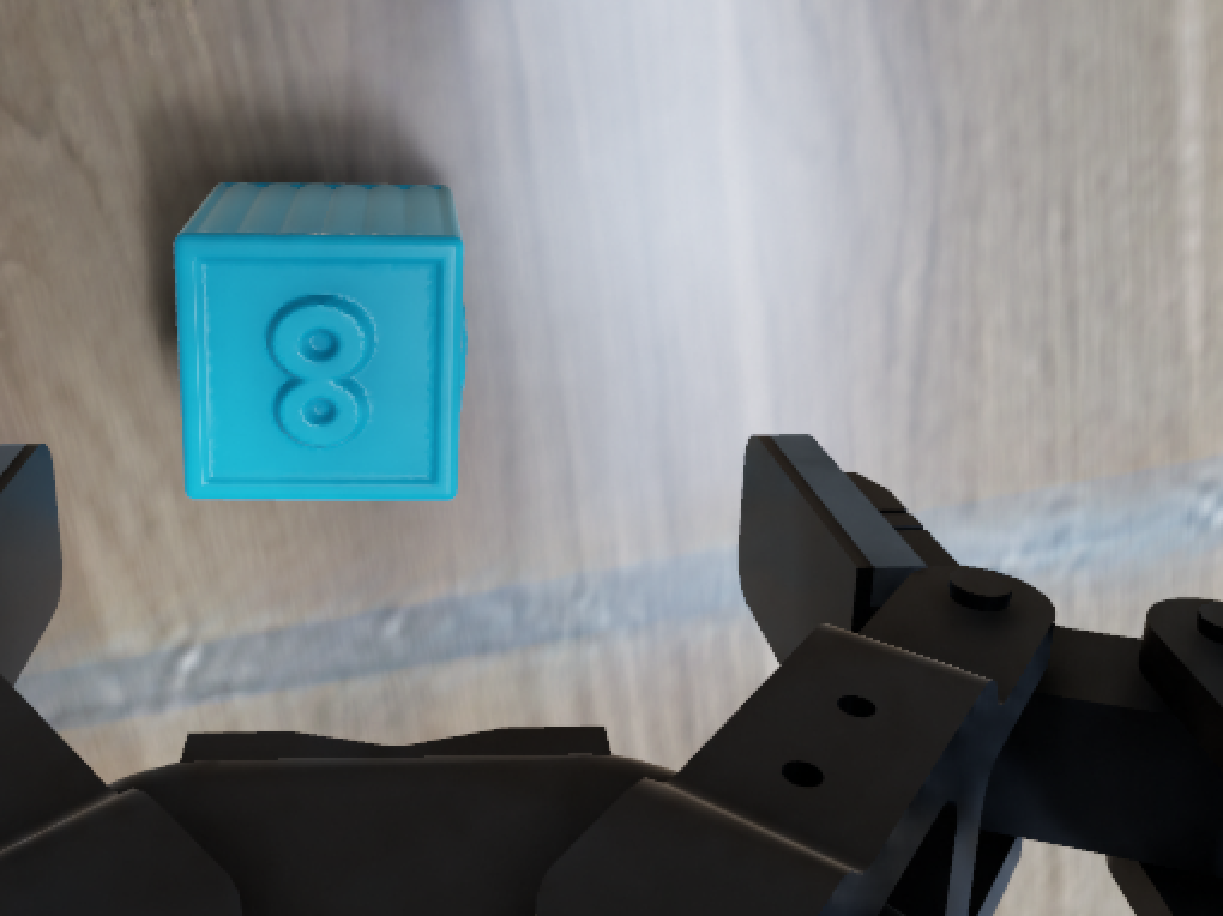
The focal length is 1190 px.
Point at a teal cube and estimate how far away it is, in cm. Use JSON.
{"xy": [310, 296], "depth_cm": 22.4}
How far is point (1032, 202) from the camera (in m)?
0.280
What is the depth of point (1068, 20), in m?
0.268
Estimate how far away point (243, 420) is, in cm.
23.1
